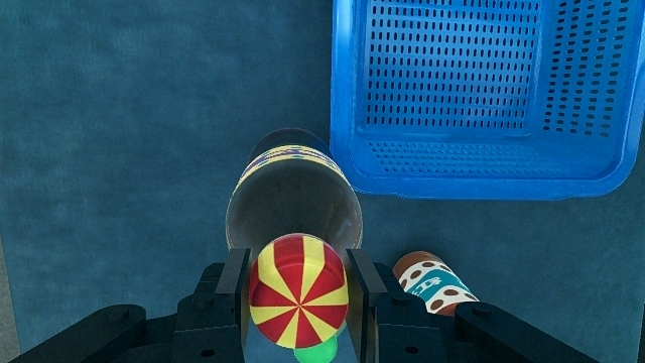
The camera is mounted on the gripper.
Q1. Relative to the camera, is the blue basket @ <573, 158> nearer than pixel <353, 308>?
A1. no

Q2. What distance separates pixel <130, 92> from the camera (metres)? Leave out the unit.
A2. 0.463

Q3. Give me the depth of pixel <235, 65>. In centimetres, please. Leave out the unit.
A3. 46.6

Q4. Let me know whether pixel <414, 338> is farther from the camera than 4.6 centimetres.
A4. yes

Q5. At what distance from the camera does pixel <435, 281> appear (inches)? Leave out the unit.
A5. 17.2

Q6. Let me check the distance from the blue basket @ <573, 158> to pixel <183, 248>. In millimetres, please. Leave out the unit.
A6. 399

